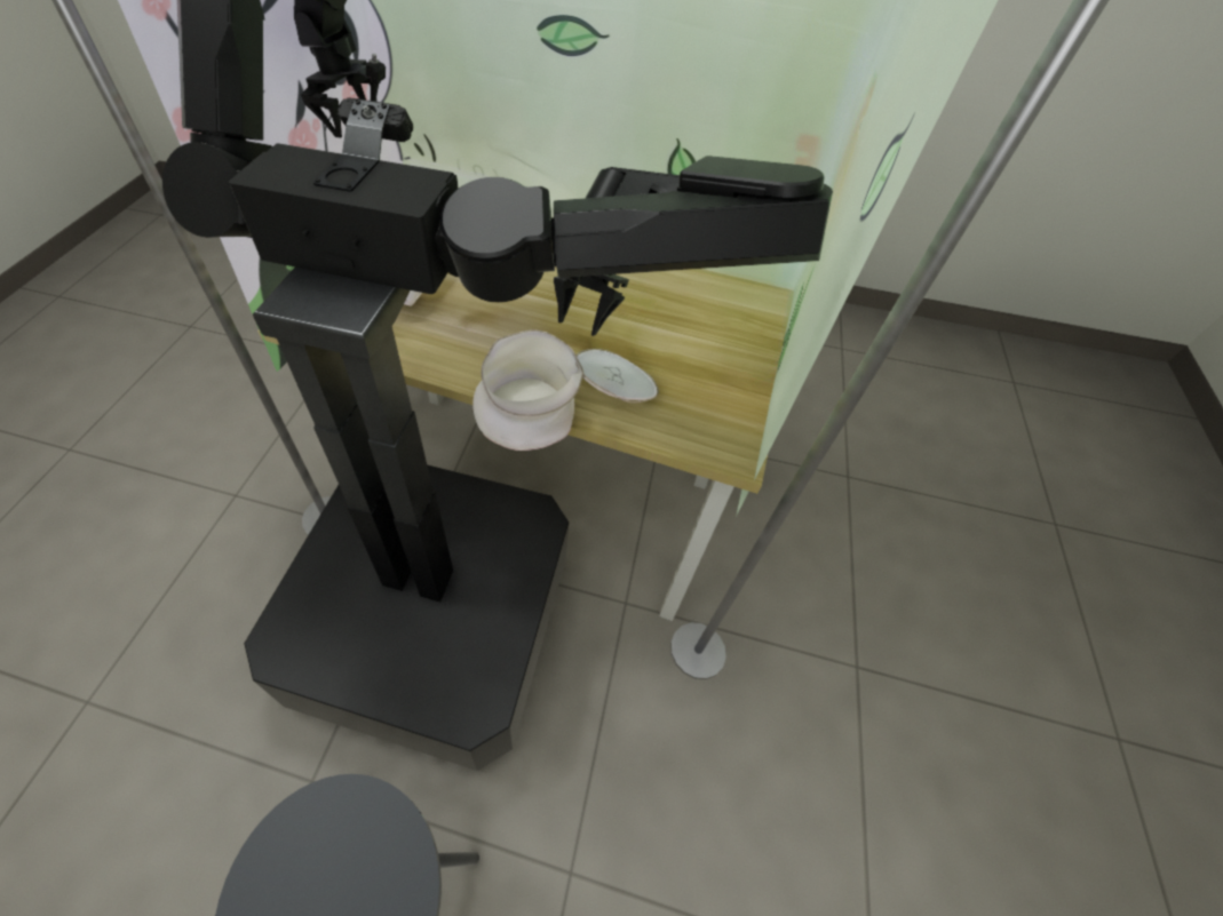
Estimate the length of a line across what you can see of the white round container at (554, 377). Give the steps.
Actual span ≈ 17.8 cm
Opposite edges: (533, 329), (573, 418)
Apparent span = √((573 − 533)² + (418 − 329)²) = 98 px
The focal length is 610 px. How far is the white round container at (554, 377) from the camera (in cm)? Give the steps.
Depth = focal length × actual span ÷ apparent span = 610 × 17.8 ÷ 98 = 110.8 cm
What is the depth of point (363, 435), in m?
1.040
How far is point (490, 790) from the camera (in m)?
1.368
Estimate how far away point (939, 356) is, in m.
2.300
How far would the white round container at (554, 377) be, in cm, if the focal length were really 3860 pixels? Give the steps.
Depth = focal length × actual span ÷ apparent span = 3860 × 17.8 ÷ 98 = 701.1 cm
